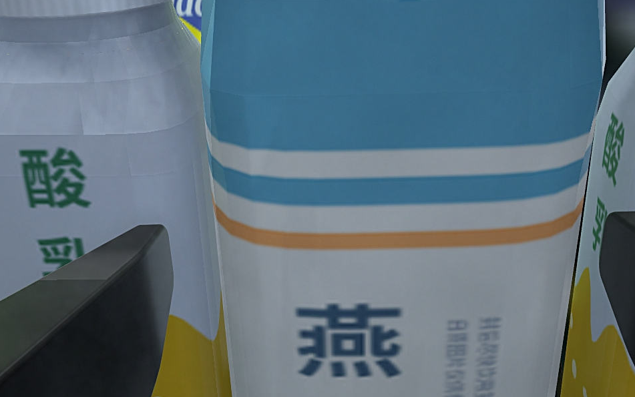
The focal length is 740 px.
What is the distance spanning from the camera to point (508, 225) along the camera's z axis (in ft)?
0.298

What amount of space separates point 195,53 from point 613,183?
8.1 cm

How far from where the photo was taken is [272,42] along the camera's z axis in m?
0.083

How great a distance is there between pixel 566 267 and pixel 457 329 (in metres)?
0.017

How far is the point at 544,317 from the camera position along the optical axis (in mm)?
98

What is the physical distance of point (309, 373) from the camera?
10.0 cm

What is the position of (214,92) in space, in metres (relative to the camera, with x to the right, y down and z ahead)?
(-0.012, -0.012, 0.086)

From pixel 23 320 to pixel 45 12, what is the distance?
6.3 centimetres

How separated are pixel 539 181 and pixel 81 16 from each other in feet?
0.259

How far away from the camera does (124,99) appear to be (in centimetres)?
12.3

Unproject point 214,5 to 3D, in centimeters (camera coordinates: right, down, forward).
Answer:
(-1.2, -2.2, 8.4)

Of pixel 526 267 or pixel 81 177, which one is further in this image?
pixel 81 177

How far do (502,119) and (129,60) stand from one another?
0.067 m

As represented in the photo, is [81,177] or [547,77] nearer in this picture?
[547,77]

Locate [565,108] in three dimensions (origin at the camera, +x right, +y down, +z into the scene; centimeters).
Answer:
(2.9, -1.0, 8.5)

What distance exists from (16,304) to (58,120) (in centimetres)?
5.2

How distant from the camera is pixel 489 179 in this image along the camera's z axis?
0.088 metres

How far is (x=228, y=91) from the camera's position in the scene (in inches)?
3.36

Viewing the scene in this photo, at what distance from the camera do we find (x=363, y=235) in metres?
0.091

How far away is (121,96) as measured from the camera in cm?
12.3

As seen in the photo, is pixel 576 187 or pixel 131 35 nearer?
pixel 576 187
